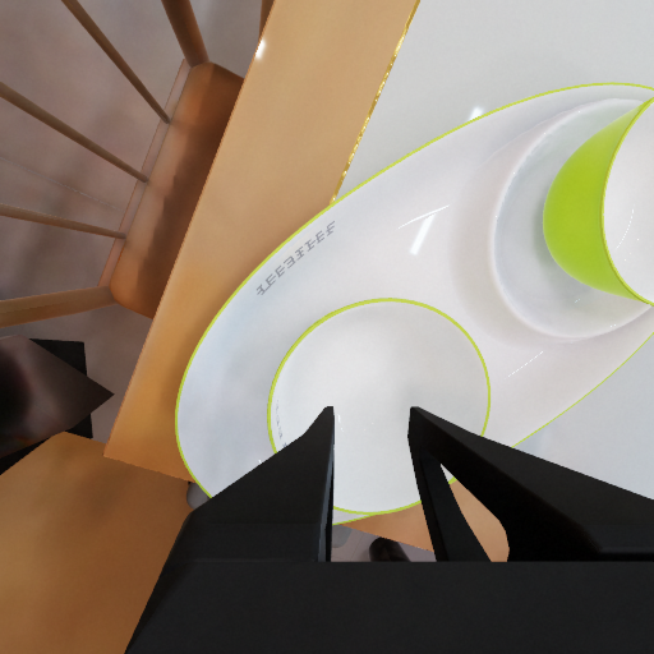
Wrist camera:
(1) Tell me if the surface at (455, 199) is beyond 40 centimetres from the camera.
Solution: Nope.
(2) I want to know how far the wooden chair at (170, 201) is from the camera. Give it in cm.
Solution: Around 47.1 centimetres.
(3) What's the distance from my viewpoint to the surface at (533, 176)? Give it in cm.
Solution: Around 21.8 centimetres.
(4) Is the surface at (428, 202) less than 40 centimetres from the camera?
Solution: Yep.
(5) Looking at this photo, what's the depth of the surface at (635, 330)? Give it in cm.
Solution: Around 22.6 centimetres.
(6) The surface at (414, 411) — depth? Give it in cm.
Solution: Around 11.2 centimetres.
